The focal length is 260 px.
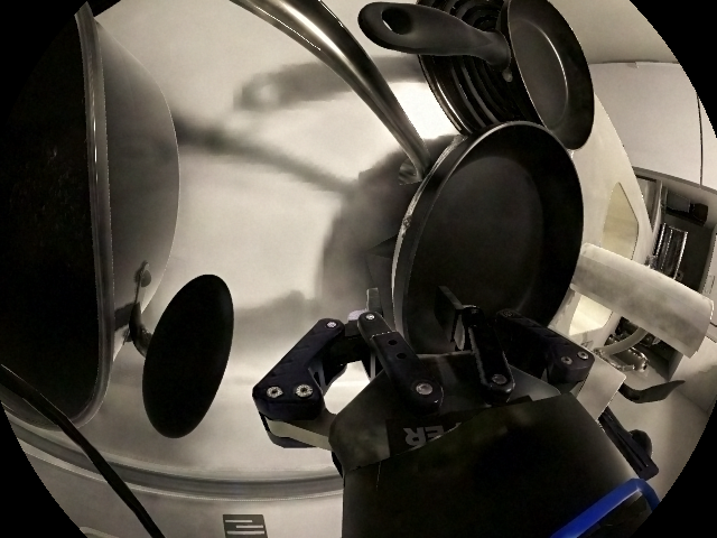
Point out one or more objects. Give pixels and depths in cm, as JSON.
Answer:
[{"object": "white paper towel roll", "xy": [626, 294], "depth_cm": 25.6}, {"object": "small black frying pan", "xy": [533, 82], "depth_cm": 19.9}, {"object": "dark green spatula", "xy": [626, 389], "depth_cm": 21.5}]

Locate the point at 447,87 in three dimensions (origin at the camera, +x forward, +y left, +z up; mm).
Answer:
(226, -96, 196)

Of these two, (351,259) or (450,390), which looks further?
(351,259)

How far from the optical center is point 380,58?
0.17 metres

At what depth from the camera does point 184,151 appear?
0.475 ft

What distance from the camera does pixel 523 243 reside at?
10.51 inches

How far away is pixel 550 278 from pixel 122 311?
0.41 metres

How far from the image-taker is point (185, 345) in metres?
0.08

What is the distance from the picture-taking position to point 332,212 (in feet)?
0.65

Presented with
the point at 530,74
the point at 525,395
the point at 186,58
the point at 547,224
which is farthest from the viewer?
the point at 547,224

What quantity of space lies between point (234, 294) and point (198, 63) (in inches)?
7.21

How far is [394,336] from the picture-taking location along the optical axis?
100 mm

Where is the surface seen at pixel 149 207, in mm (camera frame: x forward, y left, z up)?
(88, 92, 27)

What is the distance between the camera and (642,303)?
227 millimetres

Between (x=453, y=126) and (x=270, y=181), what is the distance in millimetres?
168

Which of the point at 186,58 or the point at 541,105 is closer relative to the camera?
the point at 186,58

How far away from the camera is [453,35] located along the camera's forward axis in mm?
100

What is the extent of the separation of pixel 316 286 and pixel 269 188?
0.09 metres
